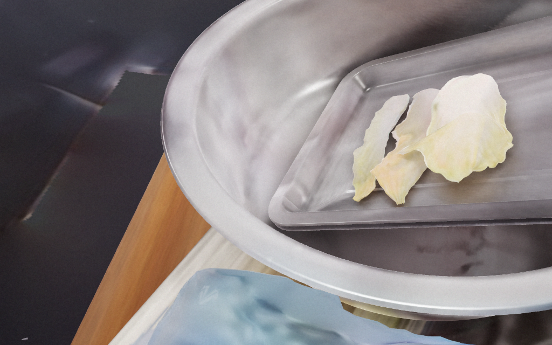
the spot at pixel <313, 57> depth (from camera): 51.2 centimeters
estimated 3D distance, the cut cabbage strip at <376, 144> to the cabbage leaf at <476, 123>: 9.4 centimeters
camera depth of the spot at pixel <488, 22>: 48.3 centimeters
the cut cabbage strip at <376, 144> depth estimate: 42.3 centimeters
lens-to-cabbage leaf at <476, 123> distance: 34.4 centimeters
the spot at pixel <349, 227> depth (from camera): 35.6 centimeters
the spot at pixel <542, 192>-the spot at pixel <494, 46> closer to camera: The spot at pixel <542, 192>
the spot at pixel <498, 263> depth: 37.5 centimeters
